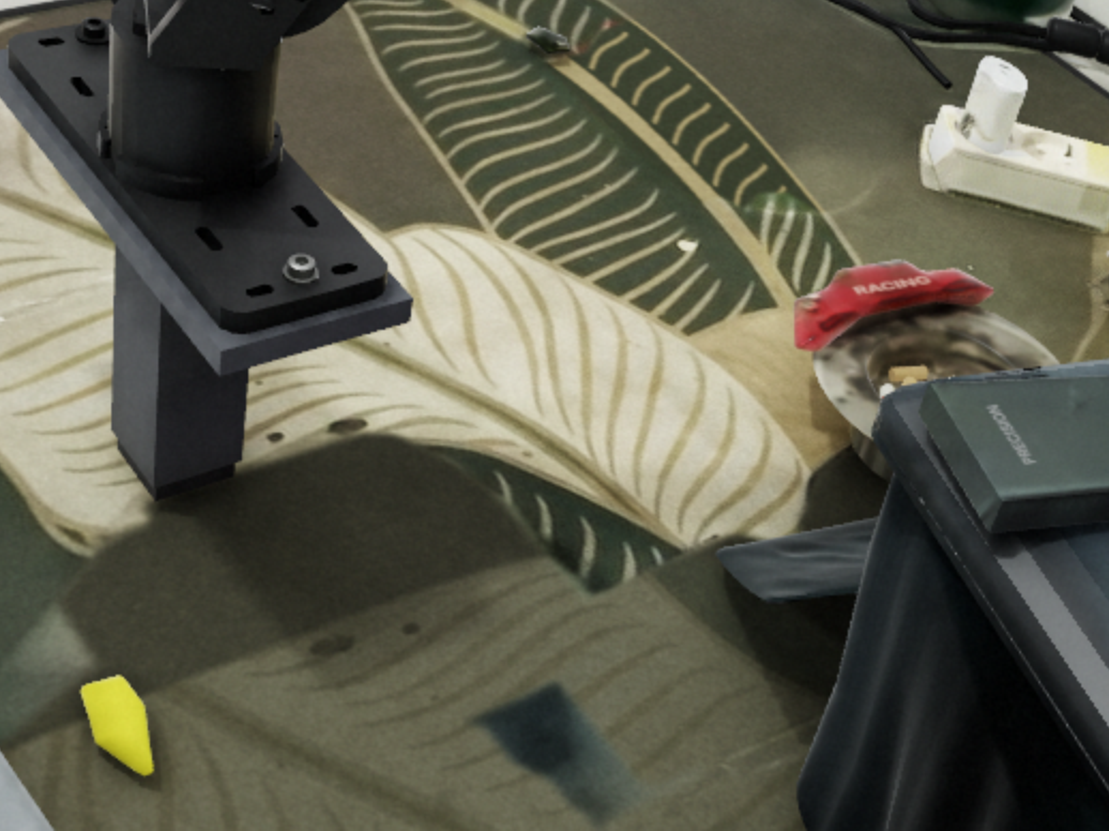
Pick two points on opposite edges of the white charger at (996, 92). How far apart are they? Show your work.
Physical size ≈ 5.4 cm
Endpoints: (979, 147), (1007, 62)
Size in the image = √((1007 - 979)² + (147 - 62)²) = 89 px
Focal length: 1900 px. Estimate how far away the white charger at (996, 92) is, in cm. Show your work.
Depth = focal length × physical size / size in the image = 1900 × 5.4 / 89 = 115.3 cm
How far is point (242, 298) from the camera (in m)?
0.694
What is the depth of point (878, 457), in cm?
96.2
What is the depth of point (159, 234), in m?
0.713
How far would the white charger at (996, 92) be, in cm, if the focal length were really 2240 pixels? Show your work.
Depth = focal length × physical size / size in the image = 2240 × 5.4 / 89 = 135.9 cm
